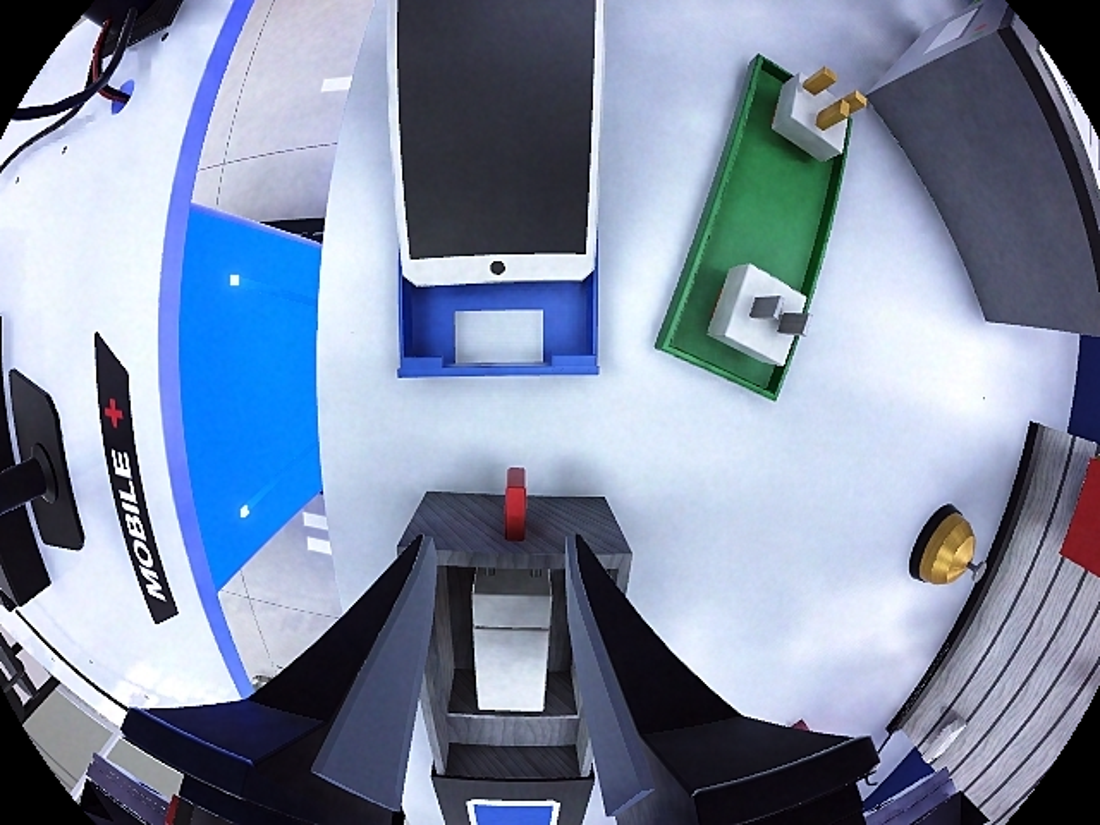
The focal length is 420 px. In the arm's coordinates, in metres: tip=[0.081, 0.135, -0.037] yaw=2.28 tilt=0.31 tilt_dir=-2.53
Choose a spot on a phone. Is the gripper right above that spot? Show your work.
Phone: pixel (485, 188)
Where the gripper would land: (507, 477)
Offset right in the image ≈ -0.004 m
Offset up in the image ≈ 0.094 m
Image right, in the arm's axes = (cos(yaw), sin(yaw)) = (cos(2.28), sin(2.28)) = (-0.651, 0.759)
Image up, in the arm's axes = (-sin(yaw), cos(yaw)) = (-0.759, -0.651)
Move = offset right × image right + offset up × image up = -0.004 × (-0.651, 0.759) + 0.094 × (-0.759, -0.651) = (-0.069, -0.064) m
New position = tip + move = (0.081, 0.135) + (-0.069, -0.064) = (0.012, 0.071) m
Length of the move = √((-0.069)² + (-0.064)²) = 0.094 m
Lined up (within 0.02 m)? 0.094 ≥ 0.02, so no
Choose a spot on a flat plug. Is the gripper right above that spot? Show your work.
Flat plug: pixel (765, 325)
Where the gripper would land: (507, 477)
Offset right in the image ≈ 0.084 m
Offset up in the image ≈ 0.056 m
Image right, in the arm's axes = (cos(yaw), sin(yaw)) = (cos(2.28), sin(2.28)) = (-0.651, 0.759)
Image up, in the arm's axes = (-sin(yaw), cos(yaw)) = (-0.759, -0.651)
Move = offset right × image right + offset up × image up = 0.084 × (-0.651, 0.759) + 0.056 × (-0.759, -0.651) = (-0.097, 0.027) m
New position = tip + move = (0.081, 0.135) + (-0.097, 0.027) = (-0.016, 0.162) m
Length of the move = √((-0.097)² + 0.027²) = 0.101 m
Lined up (within 0.02 m)? 0.101 ≥ 0.02, so no
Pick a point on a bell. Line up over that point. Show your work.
Bell: pixel (944, 543)
Where the gripper would land: (507, 477)
Offset right in the image ≈ 0.243 m
Offset up in the image ≈ -0.054 m
Image right, in the arm's axes = (cos(yaw), sin(yaw)) = (cos(2.28), sin(2.28)) = (-0.651, 0.759)
Image up, in the arm's axes = (-sin(yaw), cos(yaw)) = (-0.759, -0.651)
Move = offset right × image right + offset up × image up = 0.243 × (-0.651, 0.759) + (-0.054) × (-0.759, -0.651) = (-0.117, 0.220) m
New position = tip + move = (0.081, 0.135) + (-0.117, 0.220) = (-0.036, 0.355) m
Length of the move = √((-0.117)² + 0.220²) = 0.249 m
Lined up to begin with (within 0.02 m)? 0.249 ≥ 0.02, so no
